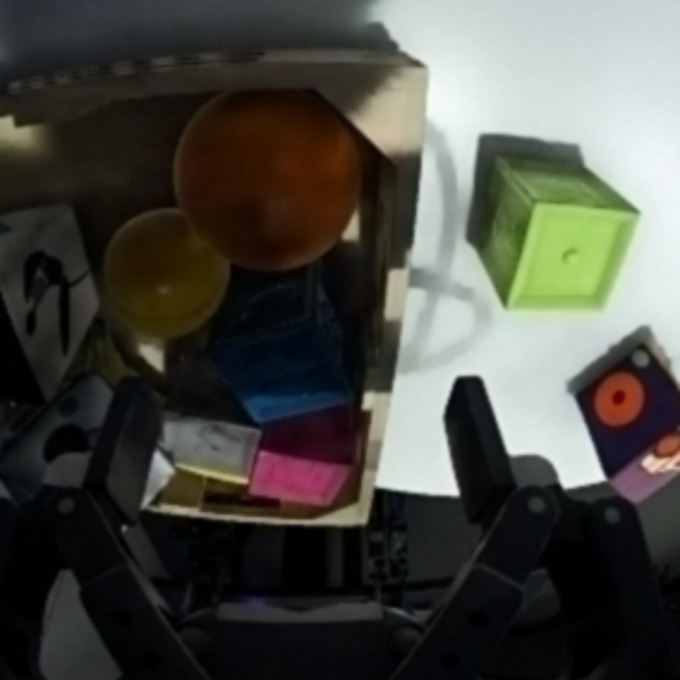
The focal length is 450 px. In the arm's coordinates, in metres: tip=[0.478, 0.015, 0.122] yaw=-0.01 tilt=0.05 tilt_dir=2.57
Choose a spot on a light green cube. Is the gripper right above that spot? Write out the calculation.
Light green cube: pixel (539, 259)
Going straight down, the gripper lands at: (313, 217)
Error right in the image ≈ 0.097 m
Error up in the image ≈ 0.006 m (as if seen from straight overhead; perspective puts the point's pixel below the landing spot)
Image right, in the arm's axes = (cos(yaw), sin(yaw)) = (cos(-0.01), sin(-0.01)) = (1.000, -0.010)
Image up, in the arm's axes = (-sin(yaw), cos(yaw)) = (0.010, 1.000)
Move = error right × image right + error up × image up = 0.097 × (1.000, -0.010) + 0.006 × (0.010, 1.000) = (0.097, 0.005) m
Goal = tip + move = (0.478, 0.015) + (0.097, 0.005) = (0.575, 0.020) m
Distance to move = √(0.097² + 0.005²) = 0.097 m
Lined up (within 0.02 m)? 0.097 ≥ 0.02, so no
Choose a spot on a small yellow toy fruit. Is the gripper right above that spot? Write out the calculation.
Small yellow toy fruit: pixel (161, 259)
Going straight down, the gripper lands at: (313, 217)
Error right in the image ≈ -0.059 m
Error up in the image ≈ 0.005 m (as if seen from straight overhead; perspective puts the point's pixel below the landing spot)
Image right, in the arm's axes = (cos(yaw), sin(yaw)) = (cos(-0.01), sin(-0.01)) = (1.000, -0.010)
Image up, in the arm's axes = (-sin(yaw), cos(yaw)) = (0.010, 1.000)
Move = error right × image right + error up × image up = -0.059 × (1.000, -0.010) + 0.005 × (0.010, 1.000) = (-0.059, 0.006) m
Goal = tip + move = (0.478, 0.015) + (-0.059, 0.006) = (0.419, 0.021) m
Distance to move = √((-0.059)² + 0.006²) = 0.059 m
Lined up (within 0.02 m)? 0.059 ≥ 0.02, so no
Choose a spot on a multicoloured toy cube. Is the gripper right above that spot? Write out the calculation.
Multicoloured toy cube: pixel (657, 413)
Going straight down, the gripper lands at: (313, 217)
Error right in the image ≈ 0.221 m
Error up in the image ≈ -0.096 m
Image right, in the arm's axes = (cos(yaw), sin(yaw)) = (cos(-0.01), sin(-0.01)) = (1.000, -0.010)
Image up, in the arm's axes = (-sin(yaw), cos(yaw)) = (0.010, 1.000)
Move = error right × image right + error up × image up = 0.221 × (1.000, -0.010) + (-0.096) × (0.010, 1.000) = (0.220, -0.098) m
Goal = tip + move = (0.478, 0.015) + (0.220, -0.098) = (0.698, -0.083) m
Distance to move = √(0.220² + (-0.098)²) = 0.241 m
Lined up (within 0.02 m)? 0.241 ≥ 0.02, so no
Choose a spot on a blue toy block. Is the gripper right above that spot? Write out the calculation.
Blue toy block: pixel (286, 348)
Going straight down, the gripper lands at: (313, 217)
Error right in the image ≈ -0.011 m
Error up in the image ≈ -0.039 m
Image right, in the arm's axes = (cos(yaw), sin(yaw)) = (cos(-0.01), sin(-0.01)) = (1.000, -0.010)
Image up, in the arm's axes = (-sin(yaw), cos(yaw)) = (0.010, 1.000)
Move = error right × image right + error up × image up = -0.011 × (1.000, -0.010) + (-0.039) × (0.010, 1.000) = (-0.011, -0.039) m
Goal = tip + move = (0.478, 0.015) + (-0.011, -0.039) = (0.467, -0.024) m
Distance to move = √((-0.011)² + (-0.039)²) = 0.041 m
Lined up (within 0.02 m)? 0.041 ≥ 0.02, so no
